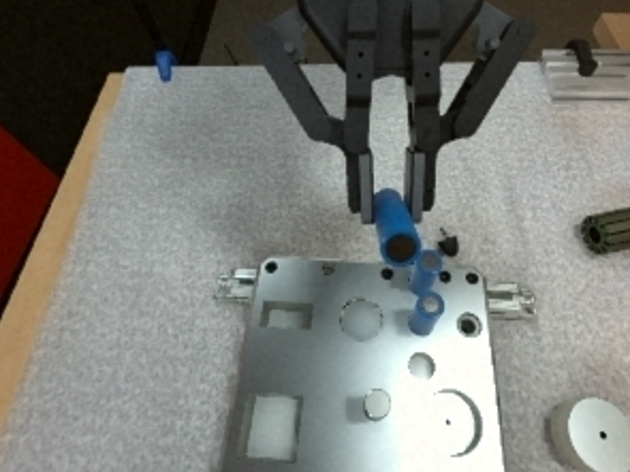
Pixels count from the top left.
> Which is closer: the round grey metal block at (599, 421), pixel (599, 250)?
round grey metal block at (599, 421)
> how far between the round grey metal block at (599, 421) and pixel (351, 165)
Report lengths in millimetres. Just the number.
270
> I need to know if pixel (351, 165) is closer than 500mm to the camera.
Yes.
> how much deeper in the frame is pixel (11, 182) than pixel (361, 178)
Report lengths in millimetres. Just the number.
615
